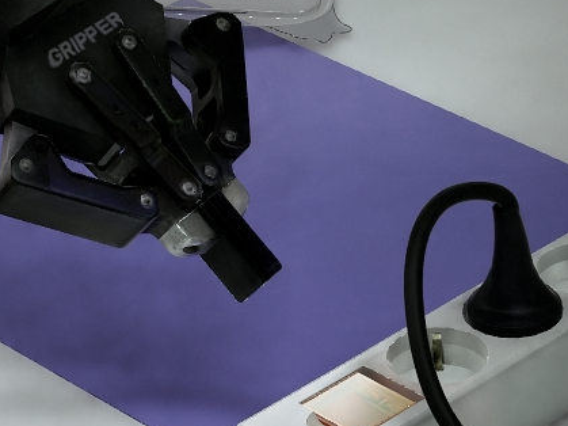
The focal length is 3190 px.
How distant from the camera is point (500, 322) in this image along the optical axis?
3.980 feet

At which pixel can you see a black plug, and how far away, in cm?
[537,305], 121.8 cm

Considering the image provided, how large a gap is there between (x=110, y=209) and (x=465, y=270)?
0.219 meters

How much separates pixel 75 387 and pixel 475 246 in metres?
0.188

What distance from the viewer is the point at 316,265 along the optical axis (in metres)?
1.339

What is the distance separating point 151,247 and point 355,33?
211 millimetres

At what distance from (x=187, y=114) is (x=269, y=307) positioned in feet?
0.489

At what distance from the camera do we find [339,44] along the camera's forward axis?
151.2 cm

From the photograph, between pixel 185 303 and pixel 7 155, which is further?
pixel 185 303

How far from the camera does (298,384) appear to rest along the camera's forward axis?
126.3 centimetres

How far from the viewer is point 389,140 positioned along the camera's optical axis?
4.681ft

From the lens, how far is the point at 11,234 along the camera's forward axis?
4.507 feet

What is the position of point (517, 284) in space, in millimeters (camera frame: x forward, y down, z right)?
(1214, 27, 89)

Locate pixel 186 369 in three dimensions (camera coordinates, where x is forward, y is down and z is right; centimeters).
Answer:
(127.6, 6.3, -3.9)

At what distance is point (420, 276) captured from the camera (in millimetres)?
1156

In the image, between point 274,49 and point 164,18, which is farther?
point 274,49

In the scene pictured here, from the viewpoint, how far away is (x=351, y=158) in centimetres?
141.5

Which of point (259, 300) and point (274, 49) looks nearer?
point (259, 300)
